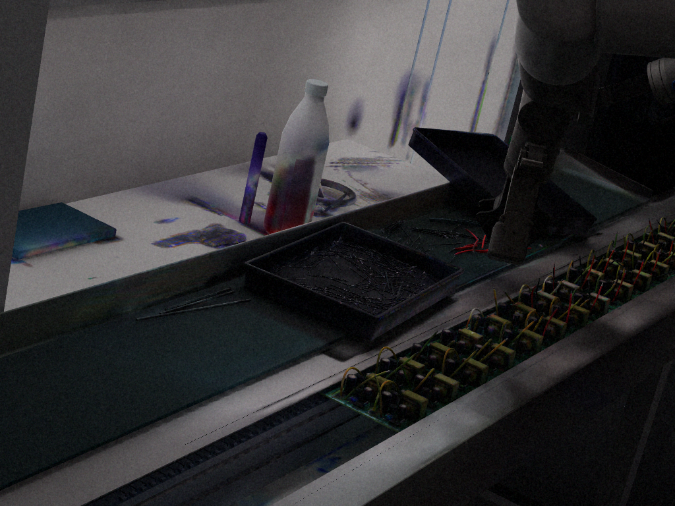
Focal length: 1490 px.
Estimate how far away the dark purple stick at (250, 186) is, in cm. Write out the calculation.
Physical size: about 13.1 cm
Edge pixels: (243, 223), (262, 132)
Apparent size = sqrt((262 - 243)^2 + (223 - 132)^2) = 93 px
Depth = focal length * physical size / apparent size = 1490 * 13.1 / 93 = 209.9 cm
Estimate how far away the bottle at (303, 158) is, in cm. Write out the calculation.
Physical size: about 6.5 cm
Edge pixels: (278, 153), (324, 163)
Apparent size = sqrt((324 - 278)^2 + (163 - 153)^2) = 47 px
Depth = focal length * physical size / apparent size = 1490 * 6.5 / 47 = 206.1 cm
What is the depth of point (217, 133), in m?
2.222
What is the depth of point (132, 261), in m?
1.840
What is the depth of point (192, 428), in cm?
132.0
